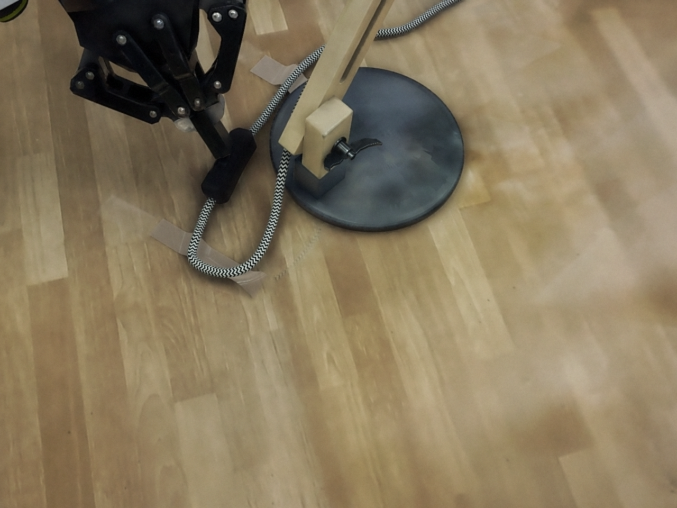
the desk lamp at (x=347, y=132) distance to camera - 469 mm
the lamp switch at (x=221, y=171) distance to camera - 507 mm
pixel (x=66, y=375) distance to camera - 452 mm
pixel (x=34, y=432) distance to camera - 435 mm
